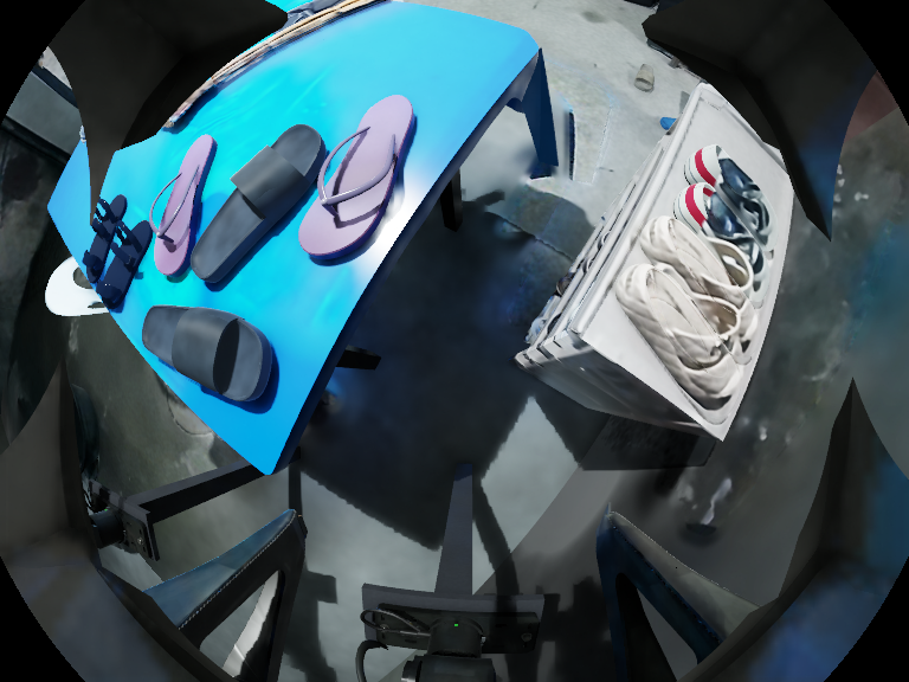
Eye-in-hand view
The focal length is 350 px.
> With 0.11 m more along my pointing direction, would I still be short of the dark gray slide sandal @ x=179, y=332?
Yes
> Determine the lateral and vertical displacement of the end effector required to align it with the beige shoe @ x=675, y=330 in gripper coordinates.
Right: 0.289 m, then down: 0.044 m
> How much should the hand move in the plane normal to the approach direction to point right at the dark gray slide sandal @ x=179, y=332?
Left: 0.339 m, then down: 0.021 m
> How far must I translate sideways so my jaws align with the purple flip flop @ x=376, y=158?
Left: 0.104 m
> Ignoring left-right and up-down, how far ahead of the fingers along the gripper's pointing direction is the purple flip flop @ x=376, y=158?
0.373 m
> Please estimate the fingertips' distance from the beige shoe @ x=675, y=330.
0.433 m
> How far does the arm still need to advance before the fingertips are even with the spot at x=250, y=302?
0.313 m
